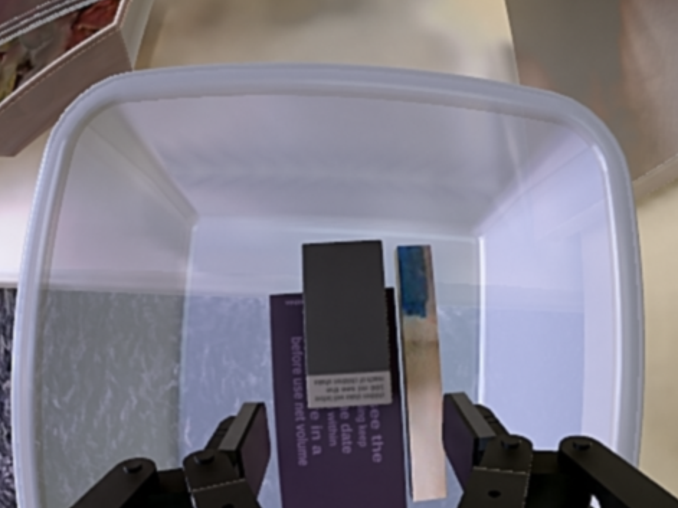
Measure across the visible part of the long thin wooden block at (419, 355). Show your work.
Actual size ≈ 13.2 cm
Endpoints: (413, 244), (429, 499)
Apparent size = √((429 - 413)² + (499 - 244)²) = 256 px
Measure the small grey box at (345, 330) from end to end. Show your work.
Actual size ≈ 7.2 cm
Endpoints: (340, 241), (350, 405)
Apparent size = √((350 - 340)² + (405 - 241)²) = 164 px
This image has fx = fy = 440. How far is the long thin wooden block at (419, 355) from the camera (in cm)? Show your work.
Depth = focal length · actual size / apparent size = 440 · 13.2 / 256 = 22.7 cm
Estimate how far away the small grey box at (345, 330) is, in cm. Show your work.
Depth = focal length · actual size / apparent size = 440 · 7.2 / 164 = 19.3 cm
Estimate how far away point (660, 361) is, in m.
0.164
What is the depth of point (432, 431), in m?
0.212
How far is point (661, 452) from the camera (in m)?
0.155
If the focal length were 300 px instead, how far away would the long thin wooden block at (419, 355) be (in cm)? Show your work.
Depth = focal length · actual size / apparent size = 300 · 13.2 / 256 = 15.5 cm
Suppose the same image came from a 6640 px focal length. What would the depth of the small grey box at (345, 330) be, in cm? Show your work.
Depth = focal length · actual size / apparent size = 6640 · 7.2 / 164 = 291.5 cm
